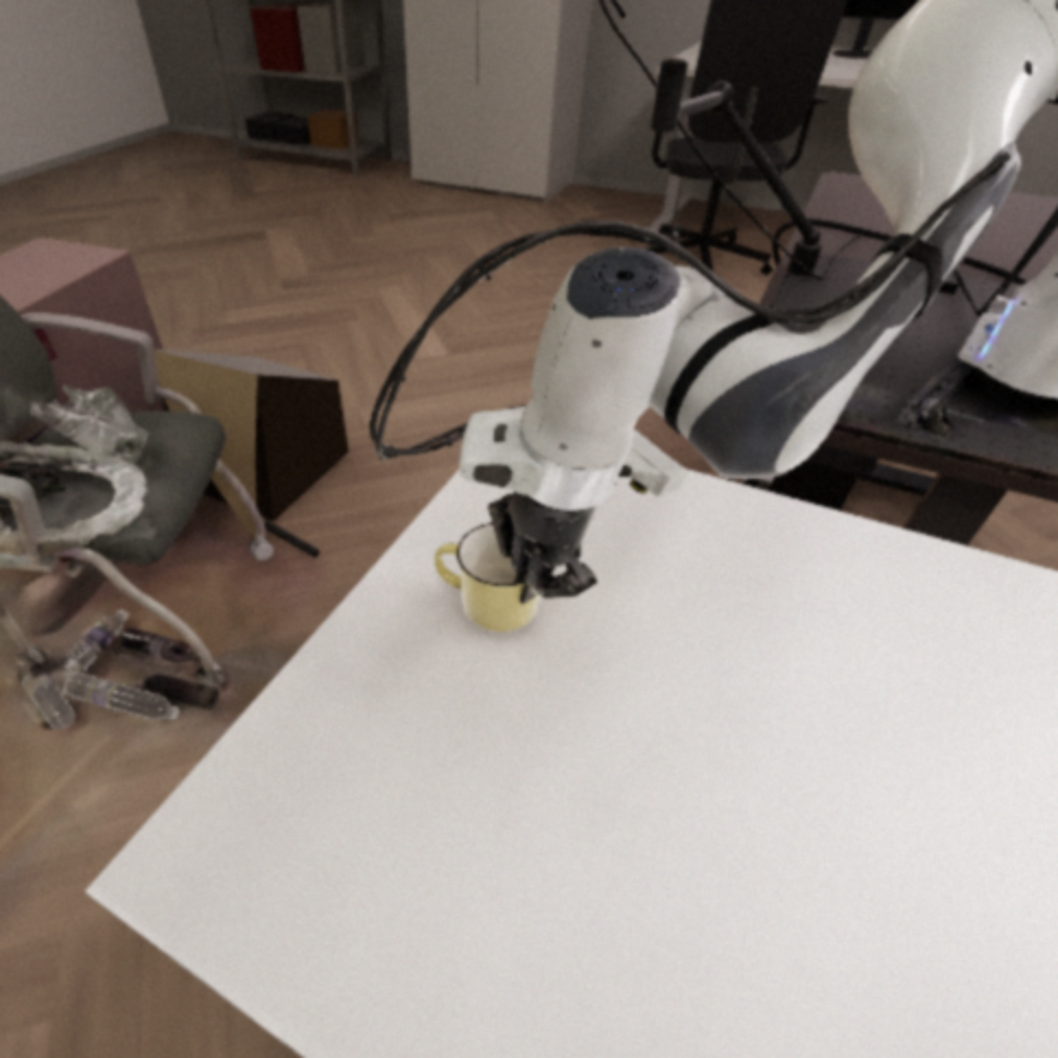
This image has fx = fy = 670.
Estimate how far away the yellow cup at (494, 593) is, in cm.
73.5
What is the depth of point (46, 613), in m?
1.763
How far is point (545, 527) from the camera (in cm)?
57.0
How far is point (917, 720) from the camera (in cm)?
65.1
